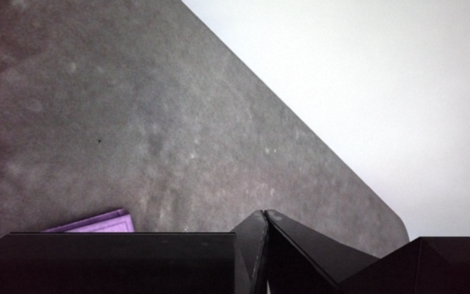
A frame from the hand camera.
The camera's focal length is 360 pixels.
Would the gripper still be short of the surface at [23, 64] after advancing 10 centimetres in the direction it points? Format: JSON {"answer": true}
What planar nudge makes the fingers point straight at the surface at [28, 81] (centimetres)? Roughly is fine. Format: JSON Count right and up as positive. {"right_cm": -21, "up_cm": 4}
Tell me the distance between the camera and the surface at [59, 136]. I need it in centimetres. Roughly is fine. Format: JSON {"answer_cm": 36}
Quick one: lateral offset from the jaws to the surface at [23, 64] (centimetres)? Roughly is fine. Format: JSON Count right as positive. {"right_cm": -22}
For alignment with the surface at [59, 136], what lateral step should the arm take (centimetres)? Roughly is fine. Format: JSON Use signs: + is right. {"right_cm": -19}
